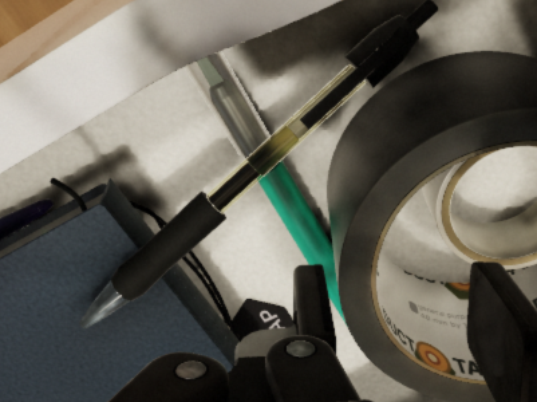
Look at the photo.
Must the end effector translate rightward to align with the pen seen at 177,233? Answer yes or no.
no
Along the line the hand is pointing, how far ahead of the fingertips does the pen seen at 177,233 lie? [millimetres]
approx. 44 millimeters
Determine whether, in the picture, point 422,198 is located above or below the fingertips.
above
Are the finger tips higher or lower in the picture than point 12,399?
higher
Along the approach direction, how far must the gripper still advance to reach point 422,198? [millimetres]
approx. 78 millimeters
